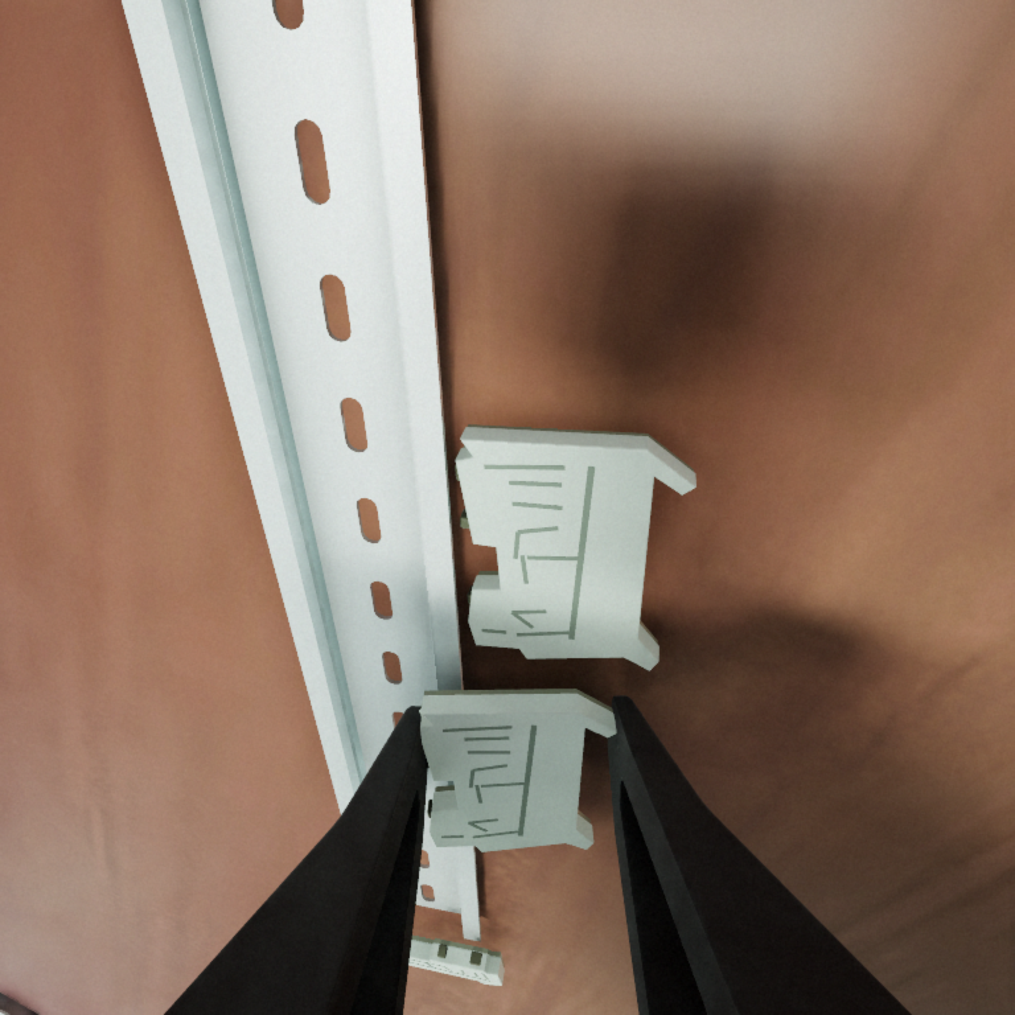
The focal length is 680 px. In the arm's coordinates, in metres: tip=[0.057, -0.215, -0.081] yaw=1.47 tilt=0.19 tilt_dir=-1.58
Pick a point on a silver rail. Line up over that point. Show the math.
Silver rail: pixel (224, 188)
Going straight down, the gripper lands at: (527, 677)
Gap right in the image ≈ -0.044 m
Gap up in the image ≈ 0.094 m
Image right, in the arm's axes = (cos(yaw), sin(yaw)) = (cos(1.47), sin(1.47)) = (0.101, 0.995)
Image up, in the arm's axes = (-sin(yaw), cos(yaw)) = (-0.995, 0.101)
Move = gap right · image right + gap up · image up = -0.044 · (0.101, 0.995) + 0.094 · (-0.995, 0.101) = (-0.098, -0.034) m
Goal = tip + move = (0.057, -0.215) + (-0.098, -0.034) = (-0.041, -0.249) m
Length of the move = √((-0.098)² + (-0.034)²) = 0.104 m
Lined up before moving (within 0.02 m)? 0.104 ≥ 0.02, so no
